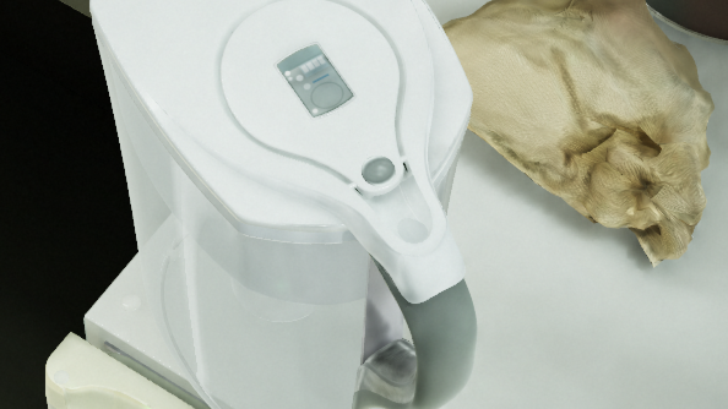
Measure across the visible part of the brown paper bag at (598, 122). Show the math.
Actual size ≈ 11.0 cm
Edge pixels: (513, 164), (698, 74)
Size in the image = √((698 − 513)² + (164 − 74)²) = 206 px
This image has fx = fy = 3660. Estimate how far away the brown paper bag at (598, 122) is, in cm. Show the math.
Depth = focal length × actual size / size in the image = 3660 × 11.0 / 206 = 195.4 cm
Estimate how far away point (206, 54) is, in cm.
164.6
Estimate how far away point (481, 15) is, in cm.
190.0
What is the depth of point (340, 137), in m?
1.621
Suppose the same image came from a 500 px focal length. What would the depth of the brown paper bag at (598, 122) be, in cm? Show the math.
Depth = focal length × actual size / size in the image = 500 × 11.0 / 206 = 26.7 cm
